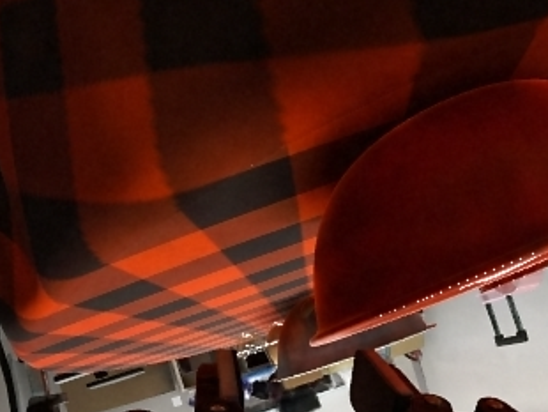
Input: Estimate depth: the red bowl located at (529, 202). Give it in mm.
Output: 108 millimeters or so.
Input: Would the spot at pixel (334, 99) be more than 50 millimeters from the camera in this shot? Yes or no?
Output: Yes
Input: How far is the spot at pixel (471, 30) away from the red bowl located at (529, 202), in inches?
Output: I get 1.8 inches.
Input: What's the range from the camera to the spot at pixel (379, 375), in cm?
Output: It's 14.1 centimeters away.
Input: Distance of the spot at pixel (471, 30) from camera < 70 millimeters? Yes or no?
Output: No
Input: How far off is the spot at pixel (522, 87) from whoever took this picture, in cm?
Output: 13.2 centimeters, roughly.
